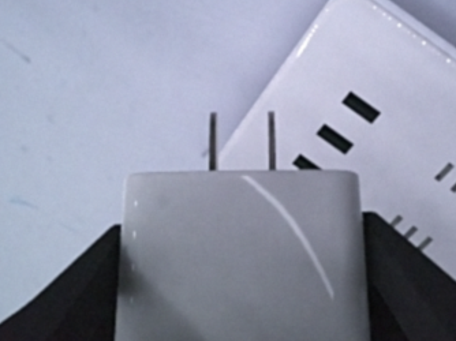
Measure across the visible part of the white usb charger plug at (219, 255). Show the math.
Actual span ≈ 4.5 cm
Edge pixels: (120, 255), (364, 255)
Span in the image = 364 − 120 = 244 px
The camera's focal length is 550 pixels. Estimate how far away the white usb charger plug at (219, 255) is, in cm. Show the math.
Distance = focal length × actual span / span in the image = 550 × 4.5 / 244 = 10.1 cm
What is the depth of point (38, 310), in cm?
7.8
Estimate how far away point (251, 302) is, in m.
0.097
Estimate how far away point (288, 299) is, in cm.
9.7
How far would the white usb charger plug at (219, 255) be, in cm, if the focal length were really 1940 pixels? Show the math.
Distance = focal length × actual span / span in the image = 1940 × 4.5 / 244 = 35.8 cm
